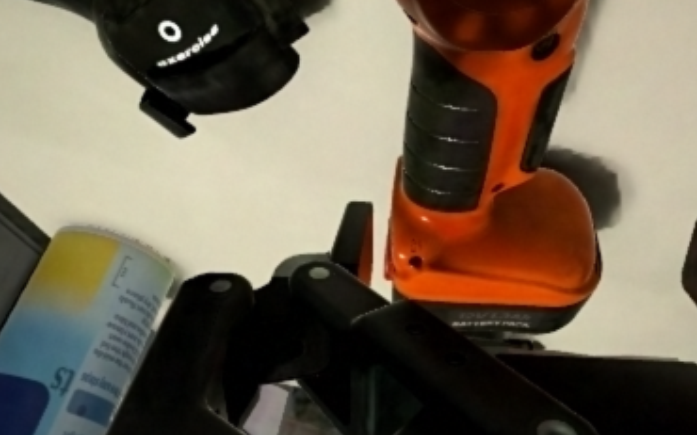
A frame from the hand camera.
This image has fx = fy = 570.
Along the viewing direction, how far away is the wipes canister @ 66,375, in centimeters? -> 44.9 cm
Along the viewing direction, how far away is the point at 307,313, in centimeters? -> 10.9 cm
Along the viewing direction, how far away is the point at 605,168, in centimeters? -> 28.7 cm
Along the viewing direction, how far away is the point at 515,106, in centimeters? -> 19.4 cm
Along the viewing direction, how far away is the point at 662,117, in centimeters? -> 25.0 cm
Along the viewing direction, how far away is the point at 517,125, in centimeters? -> 20.2 cm
